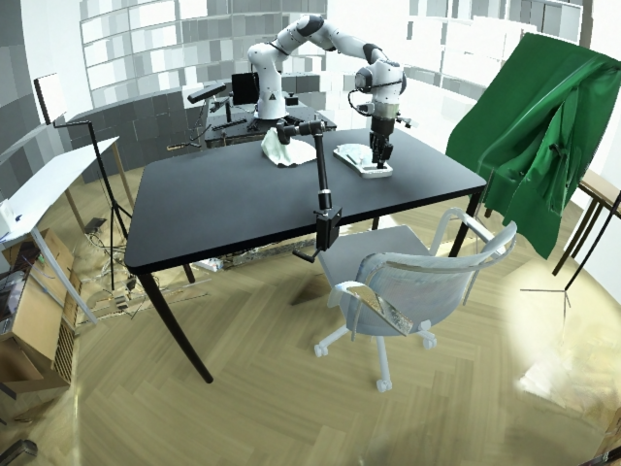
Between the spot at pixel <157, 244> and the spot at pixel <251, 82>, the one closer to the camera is the spot at pixel <157, 244>.
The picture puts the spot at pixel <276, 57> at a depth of 47.1 inches.
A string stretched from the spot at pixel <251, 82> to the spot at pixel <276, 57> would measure 25.4 inches.
